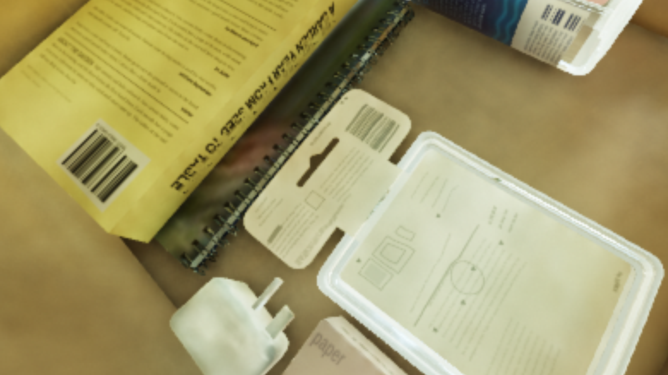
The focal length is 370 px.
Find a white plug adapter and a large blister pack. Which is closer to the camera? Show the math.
White plug adapter: at (226, 329), depth ≈ 15.3 cm
Large blister pack: at (490, 247), depth ≈ 17.3 cm
Compare the depths: 15.3 < 17.3
Closer: white plug adapter
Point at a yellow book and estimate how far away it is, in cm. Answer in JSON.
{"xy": [161, 43], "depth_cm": 22.4}
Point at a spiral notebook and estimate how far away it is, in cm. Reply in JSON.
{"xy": [297, 115], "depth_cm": 22.8}
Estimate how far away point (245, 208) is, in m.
0.217
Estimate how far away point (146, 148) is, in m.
0.196
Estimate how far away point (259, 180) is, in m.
0.213
